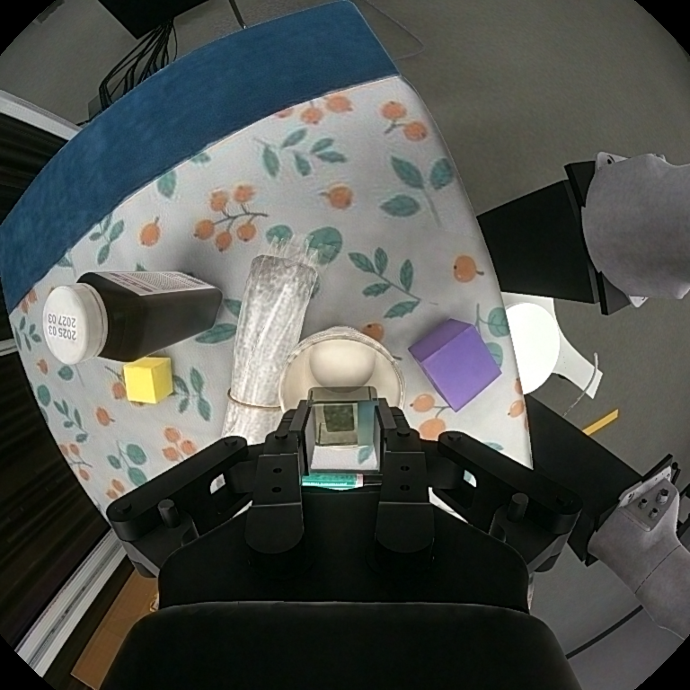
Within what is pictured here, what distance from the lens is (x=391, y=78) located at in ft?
0.716

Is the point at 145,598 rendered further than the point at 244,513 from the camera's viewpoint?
Yes

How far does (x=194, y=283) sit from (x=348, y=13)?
335 mm

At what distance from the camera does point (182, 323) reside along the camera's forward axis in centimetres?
19.4

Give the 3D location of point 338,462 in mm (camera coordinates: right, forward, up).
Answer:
(-7, 297, -118)

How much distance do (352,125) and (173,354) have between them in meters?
0.274

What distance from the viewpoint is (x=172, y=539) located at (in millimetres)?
63

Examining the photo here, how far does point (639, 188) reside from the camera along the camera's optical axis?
0.165 meters

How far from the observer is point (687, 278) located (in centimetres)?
14.8

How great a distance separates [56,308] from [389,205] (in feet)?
0.822

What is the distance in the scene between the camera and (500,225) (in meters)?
0.411

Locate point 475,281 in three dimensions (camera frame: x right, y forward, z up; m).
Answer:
(0.117, 0.257, 0.057)

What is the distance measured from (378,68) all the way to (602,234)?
274 millimetres

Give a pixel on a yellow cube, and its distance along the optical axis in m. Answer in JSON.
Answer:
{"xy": [149, 382], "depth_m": 0.241}

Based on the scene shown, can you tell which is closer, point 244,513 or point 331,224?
point 244,513

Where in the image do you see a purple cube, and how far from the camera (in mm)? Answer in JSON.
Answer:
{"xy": [453, 361], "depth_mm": 223}

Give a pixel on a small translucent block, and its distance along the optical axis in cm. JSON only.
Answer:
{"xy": [337, 419], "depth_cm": 14.4}

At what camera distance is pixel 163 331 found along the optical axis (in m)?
0.170

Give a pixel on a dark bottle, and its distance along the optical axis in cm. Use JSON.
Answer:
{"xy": [155, 302], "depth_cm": 15.1}

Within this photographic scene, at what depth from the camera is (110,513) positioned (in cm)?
5.8

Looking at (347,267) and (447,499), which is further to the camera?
(347,267)
